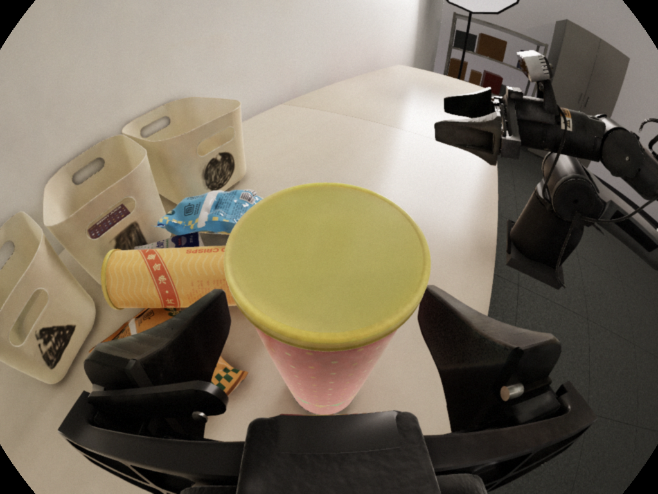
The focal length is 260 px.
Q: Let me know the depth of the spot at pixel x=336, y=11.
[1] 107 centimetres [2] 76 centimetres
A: 2
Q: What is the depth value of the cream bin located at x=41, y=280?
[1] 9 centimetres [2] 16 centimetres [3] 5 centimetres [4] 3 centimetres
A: 2
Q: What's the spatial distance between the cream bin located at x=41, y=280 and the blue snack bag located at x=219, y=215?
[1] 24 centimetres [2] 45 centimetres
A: 1
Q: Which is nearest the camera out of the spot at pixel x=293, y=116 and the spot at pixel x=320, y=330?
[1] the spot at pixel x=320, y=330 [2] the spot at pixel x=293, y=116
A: 1
